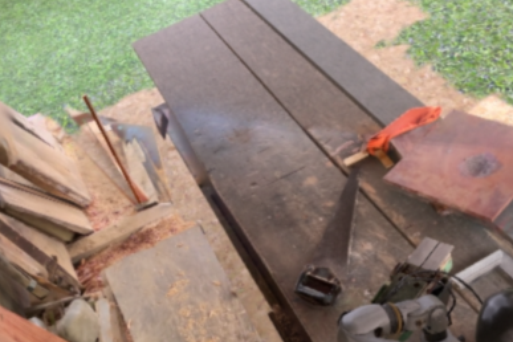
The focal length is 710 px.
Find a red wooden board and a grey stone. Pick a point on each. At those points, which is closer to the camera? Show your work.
Red wooden board: pixel (439, 149), depth ≈ 208.0 cm
Grey stone: pixel (80, 332), depth ≈ 282.7 cm
Compare the depths: 208.0 < 282.7
Closer: red wooden board
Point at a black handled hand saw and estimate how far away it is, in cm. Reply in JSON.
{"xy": [333, 259], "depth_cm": 195.1}
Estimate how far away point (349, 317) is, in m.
1.368
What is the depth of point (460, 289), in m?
1.774
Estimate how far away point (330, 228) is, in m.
2.043
